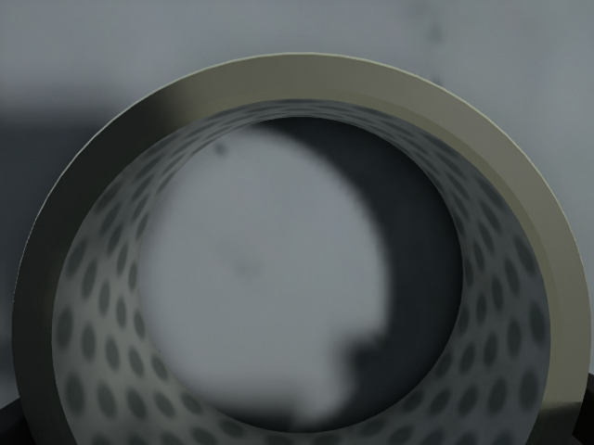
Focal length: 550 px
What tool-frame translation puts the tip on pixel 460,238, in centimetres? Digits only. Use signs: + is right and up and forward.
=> [3.4, 2.0, 2.5]
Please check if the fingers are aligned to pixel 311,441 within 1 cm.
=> no
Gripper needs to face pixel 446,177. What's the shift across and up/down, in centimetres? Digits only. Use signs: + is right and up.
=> [2.6, 3.9]
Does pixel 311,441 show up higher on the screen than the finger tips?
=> no
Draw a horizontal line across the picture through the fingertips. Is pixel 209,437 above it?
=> no
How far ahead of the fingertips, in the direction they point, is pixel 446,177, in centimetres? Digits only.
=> 1.4
